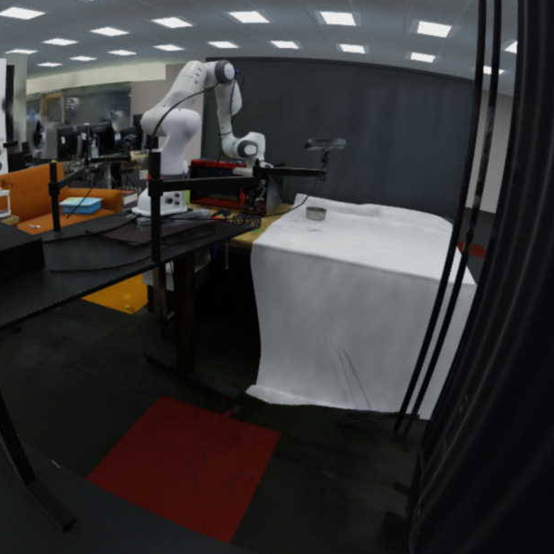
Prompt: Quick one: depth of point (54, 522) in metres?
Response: approximately 1.00 m

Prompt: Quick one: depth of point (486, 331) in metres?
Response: approximately 1.11 m

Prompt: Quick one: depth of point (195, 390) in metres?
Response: approximately 1.82 m

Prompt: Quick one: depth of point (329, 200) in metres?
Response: approximately 2.44 m

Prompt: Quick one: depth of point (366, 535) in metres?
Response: approximately 1.15 m

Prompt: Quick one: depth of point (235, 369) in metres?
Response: approximately 2.02 m

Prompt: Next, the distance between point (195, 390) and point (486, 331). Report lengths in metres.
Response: approximately 1.34 m

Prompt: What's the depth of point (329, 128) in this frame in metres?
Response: approximately 2.32 m

